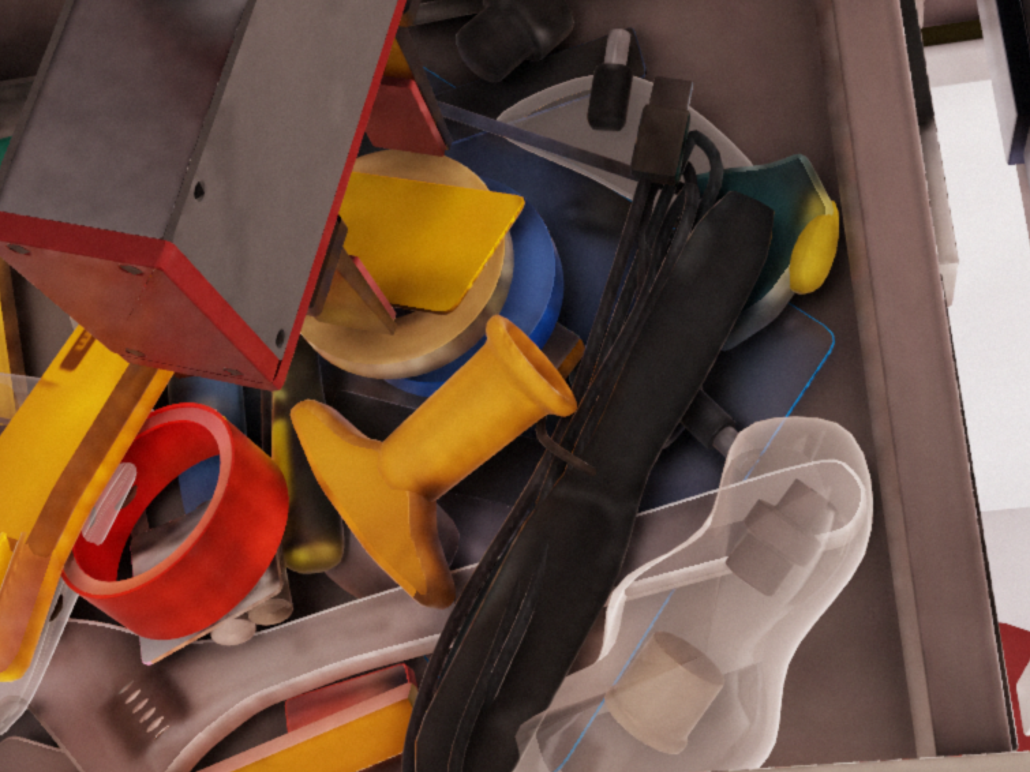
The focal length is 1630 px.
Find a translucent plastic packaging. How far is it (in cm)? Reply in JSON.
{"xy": [742, 630], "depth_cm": 44.0}
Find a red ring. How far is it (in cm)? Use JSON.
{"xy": [212, 550], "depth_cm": 46.9}
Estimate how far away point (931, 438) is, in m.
0.39
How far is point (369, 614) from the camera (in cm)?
49.2
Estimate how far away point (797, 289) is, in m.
0.49
